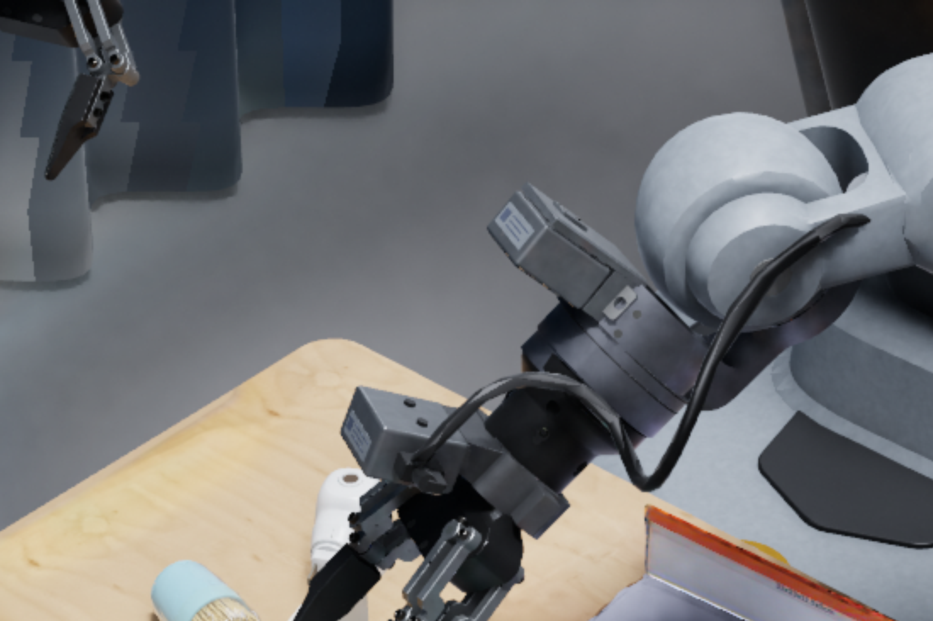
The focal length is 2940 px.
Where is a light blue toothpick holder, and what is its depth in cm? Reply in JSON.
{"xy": [185, 586], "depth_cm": 159.4}
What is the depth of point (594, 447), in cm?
134.6
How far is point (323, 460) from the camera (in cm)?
174.0
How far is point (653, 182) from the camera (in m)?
1.323
